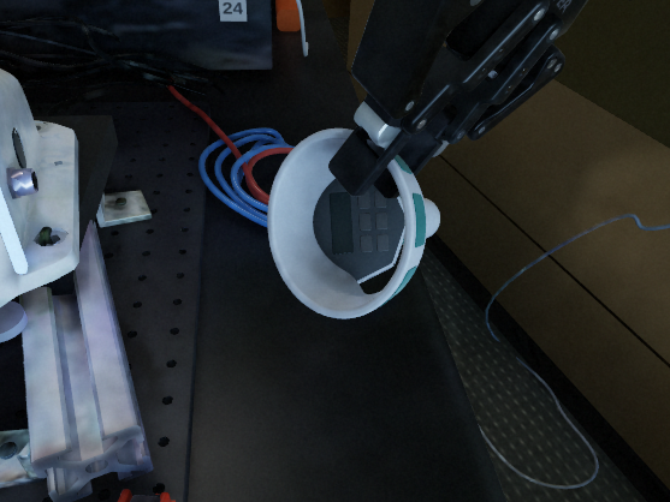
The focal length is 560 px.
How far back from the lens is the point at 12,386 in centimetres? Round it.
Answer:
32 cm.
depth of the white ring at 308,216
Give it in centimetres. Round it.
Answer:
31 cm.
From where the camera stands, is the point at 212,284 or the point at 454,46 closer?
Answer:
The point at 454,46.
Which of the point at 190,370 and the point at 592,386 is the camera farther from?
Answer:
The point at 592,386.
depth from camera for the point at 37,95
Give it in centimetres. Round it.
Answer:
60 cm.
Estimate the camera's range to the point at 504,446. Give it in centimetres. Round it.
Answer:
106 cm.
Any idea how far the point at 190,370 is from the point at 212,284 in centimetres? Round it.
Answer:
9 cm.
